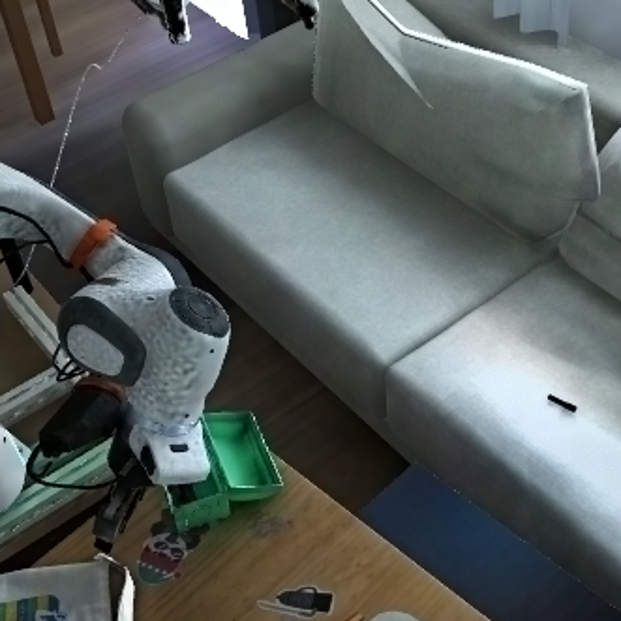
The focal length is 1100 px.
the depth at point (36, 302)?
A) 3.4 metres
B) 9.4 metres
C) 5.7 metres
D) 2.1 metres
D) 2.1 metres
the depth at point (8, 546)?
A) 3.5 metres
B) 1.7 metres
B) 1.7 metres
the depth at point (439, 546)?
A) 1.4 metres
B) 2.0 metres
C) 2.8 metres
B) 2.0 metres
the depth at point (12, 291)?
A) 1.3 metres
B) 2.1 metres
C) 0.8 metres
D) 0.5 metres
B) 2.1 metres
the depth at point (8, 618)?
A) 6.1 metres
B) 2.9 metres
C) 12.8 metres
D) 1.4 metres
D) 1.4 metres
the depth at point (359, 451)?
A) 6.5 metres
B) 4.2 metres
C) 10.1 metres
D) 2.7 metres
D) 2.7 metres
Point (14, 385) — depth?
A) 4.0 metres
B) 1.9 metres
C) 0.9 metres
B) 1.9 metres
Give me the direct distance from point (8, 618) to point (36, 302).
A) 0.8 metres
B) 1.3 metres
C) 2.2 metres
A) 0.8 metres
